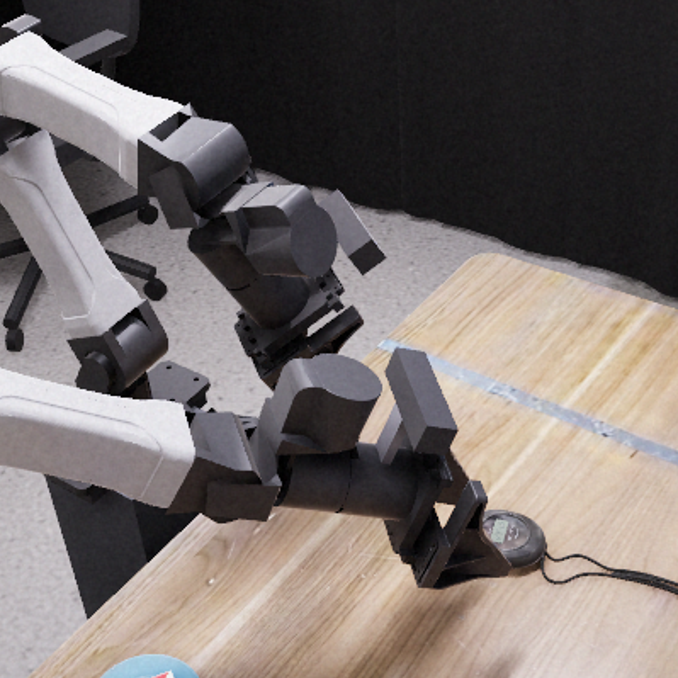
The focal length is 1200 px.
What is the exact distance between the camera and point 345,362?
35.41 inches

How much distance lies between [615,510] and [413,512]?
281 millimetres

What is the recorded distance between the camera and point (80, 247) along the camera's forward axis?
3.665 feet

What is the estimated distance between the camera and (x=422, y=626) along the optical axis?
1.043 metres

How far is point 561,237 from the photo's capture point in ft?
9.500

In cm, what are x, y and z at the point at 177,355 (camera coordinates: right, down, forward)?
(-37.5, 4.0, 276.9)

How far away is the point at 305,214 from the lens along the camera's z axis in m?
0.928

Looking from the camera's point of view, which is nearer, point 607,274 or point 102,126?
point 102,126

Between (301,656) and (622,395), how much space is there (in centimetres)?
44.7

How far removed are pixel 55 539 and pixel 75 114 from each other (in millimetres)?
1518

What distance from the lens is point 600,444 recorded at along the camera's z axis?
47.33 inches

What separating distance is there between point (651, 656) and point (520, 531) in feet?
0.500

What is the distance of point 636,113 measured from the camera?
259.5 cm

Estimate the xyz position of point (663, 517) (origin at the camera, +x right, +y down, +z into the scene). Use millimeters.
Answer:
(292, 160, 1123)

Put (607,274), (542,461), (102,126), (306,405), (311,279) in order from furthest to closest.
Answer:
1. (607,274)
2. (542,461)
3. (311,279)
4. (102,126)
5. (306,405)

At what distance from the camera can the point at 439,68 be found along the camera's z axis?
111.06 inches

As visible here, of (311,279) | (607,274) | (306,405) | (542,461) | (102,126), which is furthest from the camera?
(607,274)

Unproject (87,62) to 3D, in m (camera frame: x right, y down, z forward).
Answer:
(-0.531, -0.586, 2.481)

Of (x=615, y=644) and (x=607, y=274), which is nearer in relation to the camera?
(x=615, y=644)

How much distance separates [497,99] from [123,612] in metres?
1.967

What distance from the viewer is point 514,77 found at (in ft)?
8.884

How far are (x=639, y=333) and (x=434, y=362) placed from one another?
224 millimetres

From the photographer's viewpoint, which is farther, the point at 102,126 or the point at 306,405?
the point at 102,126
